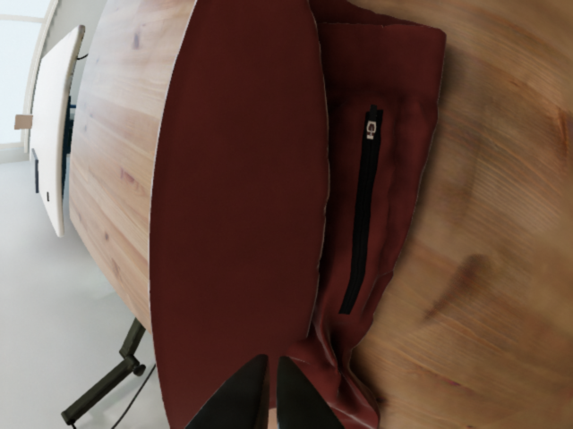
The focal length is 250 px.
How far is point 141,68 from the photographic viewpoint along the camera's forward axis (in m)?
0.27

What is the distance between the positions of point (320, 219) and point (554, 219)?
17.2cm

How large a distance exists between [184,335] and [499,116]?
0.25 m

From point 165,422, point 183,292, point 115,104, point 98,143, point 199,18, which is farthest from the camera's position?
point 165,422

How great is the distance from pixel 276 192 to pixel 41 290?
3.234 feet

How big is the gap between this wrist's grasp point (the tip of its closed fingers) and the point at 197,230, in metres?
0.07

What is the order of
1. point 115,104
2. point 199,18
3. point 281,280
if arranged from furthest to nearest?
point 115,104, point 281,280, point 199,18

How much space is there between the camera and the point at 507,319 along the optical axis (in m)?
0.13

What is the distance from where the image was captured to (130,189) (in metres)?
0.32

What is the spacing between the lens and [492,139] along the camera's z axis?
0.12m

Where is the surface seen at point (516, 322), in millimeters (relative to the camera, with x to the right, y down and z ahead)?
(177, 83, 123)

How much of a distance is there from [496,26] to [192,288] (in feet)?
0.88

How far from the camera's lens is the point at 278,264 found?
14.2 centimetres

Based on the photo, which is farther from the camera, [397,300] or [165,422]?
[165,422]

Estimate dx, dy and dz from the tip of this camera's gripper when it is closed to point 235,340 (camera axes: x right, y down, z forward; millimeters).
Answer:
(-30, 31, 76)

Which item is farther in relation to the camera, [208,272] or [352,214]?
[352,214]

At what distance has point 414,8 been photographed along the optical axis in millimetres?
124

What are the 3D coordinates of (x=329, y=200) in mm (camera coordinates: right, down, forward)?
(29, -9, 165)

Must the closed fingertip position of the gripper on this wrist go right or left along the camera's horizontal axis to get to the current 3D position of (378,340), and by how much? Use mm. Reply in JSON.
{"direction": "right", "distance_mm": 80}

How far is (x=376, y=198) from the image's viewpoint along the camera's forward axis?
0.16 metres

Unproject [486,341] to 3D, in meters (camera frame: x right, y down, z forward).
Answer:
(0.159, 0.101, 0.137)

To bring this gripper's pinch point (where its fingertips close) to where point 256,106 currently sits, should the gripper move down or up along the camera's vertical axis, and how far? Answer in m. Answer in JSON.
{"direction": "up", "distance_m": 0.102}

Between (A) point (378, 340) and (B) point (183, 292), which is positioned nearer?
(B) point (183, 292)

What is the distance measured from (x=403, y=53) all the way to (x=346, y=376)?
0.24 m

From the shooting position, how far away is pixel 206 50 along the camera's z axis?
0.09 metres

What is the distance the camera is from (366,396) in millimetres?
172

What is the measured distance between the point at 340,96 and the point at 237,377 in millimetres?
155
